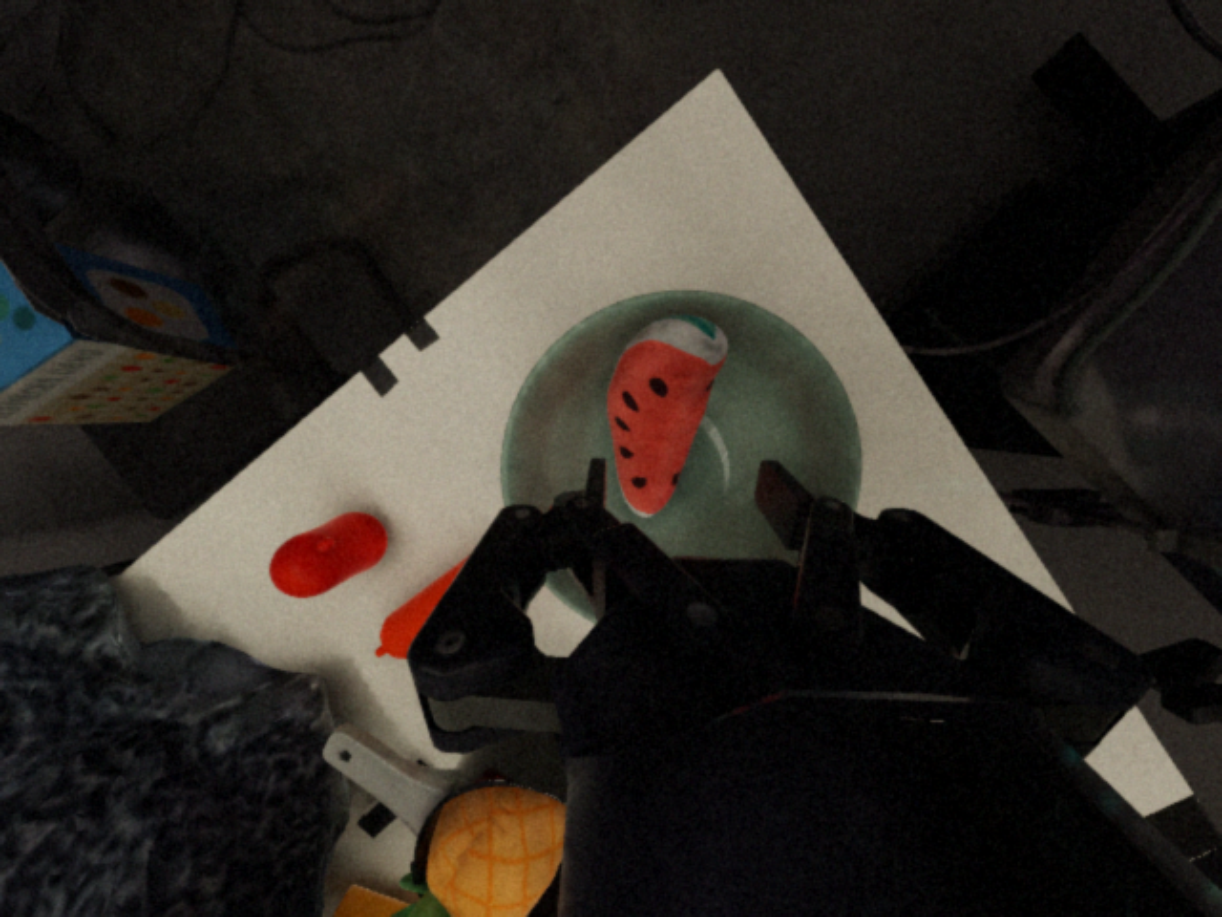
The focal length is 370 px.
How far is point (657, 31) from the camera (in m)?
0.901
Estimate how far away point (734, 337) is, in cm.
18.1
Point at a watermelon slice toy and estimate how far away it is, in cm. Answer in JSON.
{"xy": [669, 396], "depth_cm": 16.6}
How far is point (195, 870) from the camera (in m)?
0.196
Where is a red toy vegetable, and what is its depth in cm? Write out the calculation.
Location: (321, 570)
Endpoints: (315, 528), (342, 582)
Apparent size = √((342 − 315)² + (582 − 528)²) = 60 px
Real size ≈ 3.9 cm
Depth = focal length × real size ÷ apparent size = 370 × 3.9 ÷ 60 = 24.1 cm
